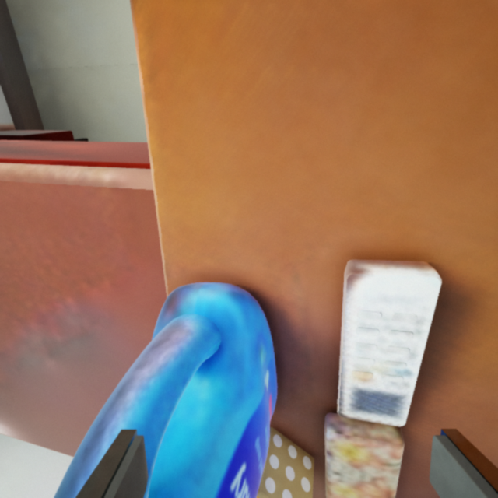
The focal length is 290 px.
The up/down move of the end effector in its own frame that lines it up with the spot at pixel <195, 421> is 4.4 cm down.
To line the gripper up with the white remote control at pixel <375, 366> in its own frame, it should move 7.0 cm to the right and 3.1 cm down.
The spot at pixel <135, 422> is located 6.6 cm from the end effector's fingertips.
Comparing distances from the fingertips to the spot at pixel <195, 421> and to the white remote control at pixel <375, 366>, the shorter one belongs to the spot at pixel <195, 421>.
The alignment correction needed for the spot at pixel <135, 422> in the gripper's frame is 5.5 cm to the left and 1.5 cm down.
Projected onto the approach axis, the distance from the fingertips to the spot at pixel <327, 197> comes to 9.6 cm.
